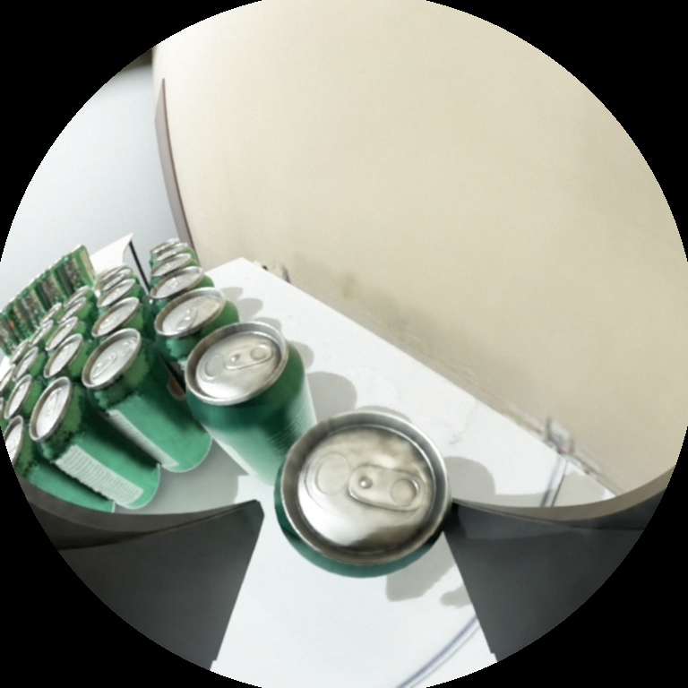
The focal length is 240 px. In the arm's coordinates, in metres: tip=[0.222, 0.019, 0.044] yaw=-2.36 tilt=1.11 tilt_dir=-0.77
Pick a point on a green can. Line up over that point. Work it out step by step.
Green can: pixel (270, 387)
Where the gripper would land: (351, 527)
Error right in the picture ≈ -0.035 m
Error up in the picture ≈ 0.047 m
Picture right, in the arm's axes = (cos(yaw), sin(yaw)) = (cos(-2.36), sin(-2.36)) = (-0.710, -0.704)
Picture up, in the arm's axes = (-sin(yaw), cos(yaw)) = (0.704, -0.710)
Move = error right × picture right + error up × picture up = -0.035 × (-0.710, -0.704) + 0.047 × (0.704, -0.710) = (0.058, -0.009) m
New position = tip + move = (0.222, 0.019) + (0.058, -0.009) = (0.280, 0.010) m
Length of the move = √(0.058² + (-0.009)²) = 0.059 m
Lined up already (within 0.02 m)? 0.059 ≥ 0.02, so no
